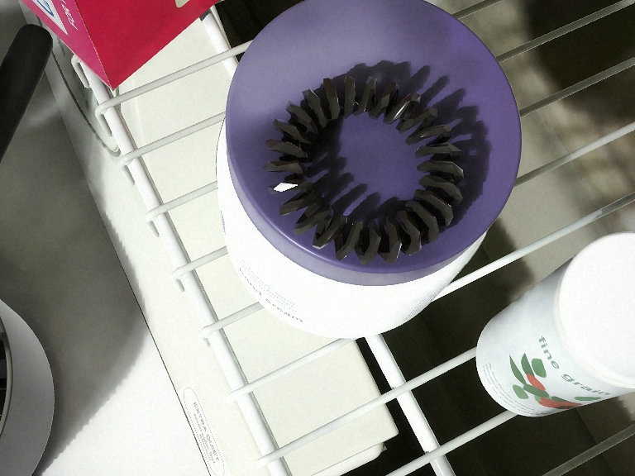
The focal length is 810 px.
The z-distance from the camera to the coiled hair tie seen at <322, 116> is 21 cm.
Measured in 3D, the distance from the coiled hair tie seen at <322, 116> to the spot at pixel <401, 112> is 2 cm.
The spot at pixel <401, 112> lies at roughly 21 cm from the camera.
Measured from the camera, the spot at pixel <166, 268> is 55 cm away.
